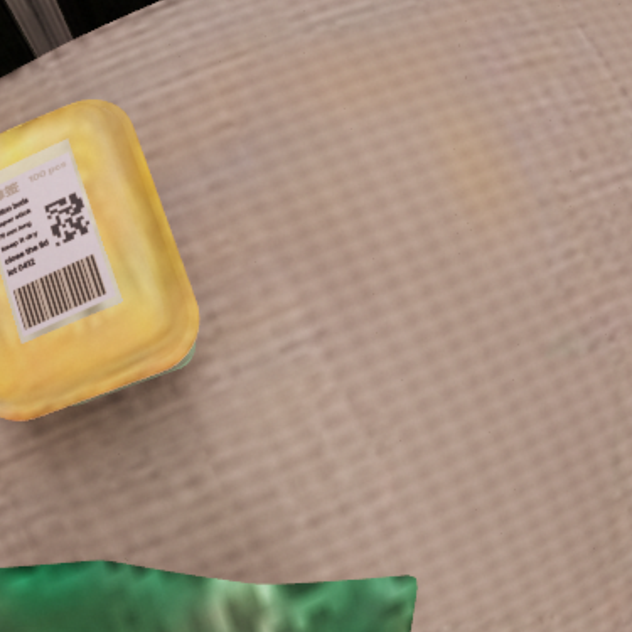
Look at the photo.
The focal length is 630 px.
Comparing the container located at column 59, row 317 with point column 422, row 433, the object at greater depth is point column 422, row 433.
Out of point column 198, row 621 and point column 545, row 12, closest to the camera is point column 198, row 621.
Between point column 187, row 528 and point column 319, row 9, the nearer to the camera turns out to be point column 187, row 528.
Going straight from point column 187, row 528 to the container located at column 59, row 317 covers 11cm.
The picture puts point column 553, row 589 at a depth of 23cm.
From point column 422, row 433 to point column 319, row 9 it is 19cm.
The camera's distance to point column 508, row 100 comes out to 27cm.
